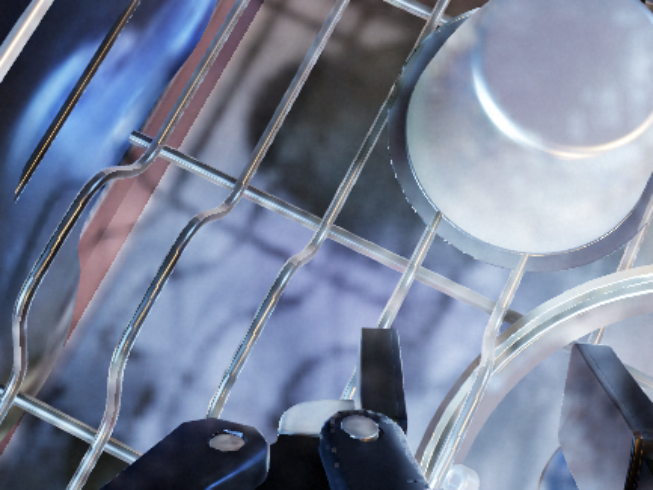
**Question:** Give the depth of the spot at pixel column 579, row 469 relative to the camera.
**Answer:** 0.155 m

**Question:** What's the z-distance of the spot at pixel column 303, row 409 from the camera?
**Answer:** 0.139 m

**Question:** Is the distance from the camera to the spot at pixel column 276, row 264 greater than the distance to the small metal bowl at column 578, row 67? Write 1 for yes and 0 for no.
**Answer:** 1

**Question:** Check whether the distance from the camera to the spot at pixel column 222, row 323 is below 0.2 m. Write 1 for yes and 0 for no.
**Answer:** 0

